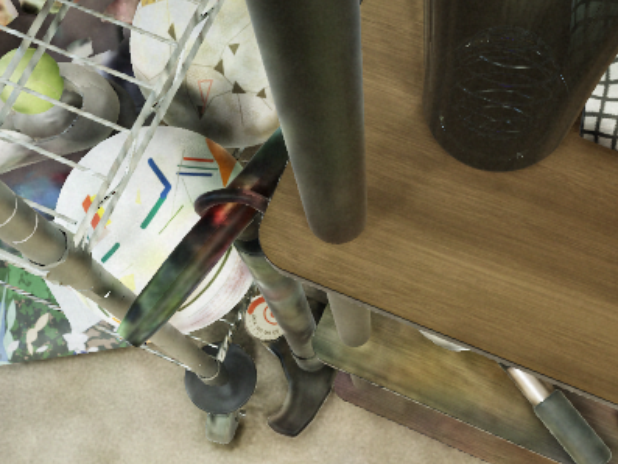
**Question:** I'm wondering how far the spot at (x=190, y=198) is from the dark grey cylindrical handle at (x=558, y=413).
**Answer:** About 36.5 centimetres

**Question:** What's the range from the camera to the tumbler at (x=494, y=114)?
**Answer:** About 33.5 centimetres

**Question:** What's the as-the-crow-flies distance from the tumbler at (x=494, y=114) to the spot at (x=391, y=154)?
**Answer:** About 8.2 centimetres

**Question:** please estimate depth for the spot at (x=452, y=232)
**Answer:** About 39.5 centimetres

